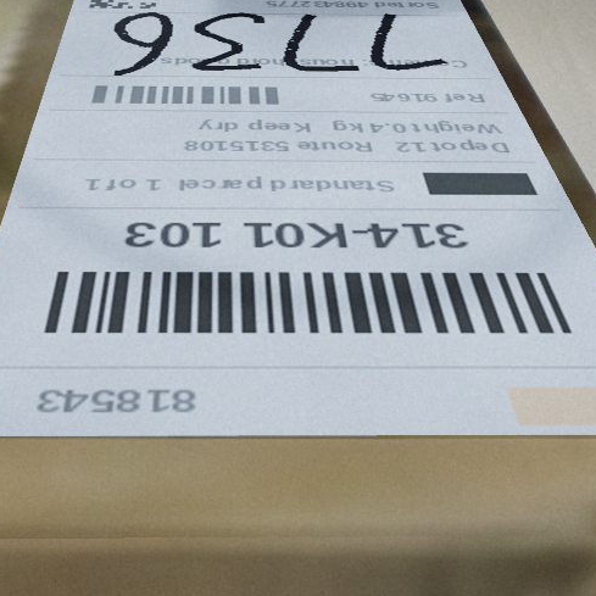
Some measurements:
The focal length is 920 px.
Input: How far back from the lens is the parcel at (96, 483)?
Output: Approx. 82 mm
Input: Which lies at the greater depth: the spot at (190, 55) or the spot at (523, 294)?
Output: The spot at (190, 55)
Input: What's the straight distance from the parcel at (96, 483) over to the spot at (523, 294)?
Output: Approx. 54 mm
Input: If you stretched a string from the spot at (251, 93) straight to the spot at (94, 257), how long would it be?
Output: Approx. 49 mm
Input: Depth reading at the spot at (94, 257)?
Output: Approx. 109 mm
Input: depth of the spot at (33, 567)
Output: Approx. 79 mm
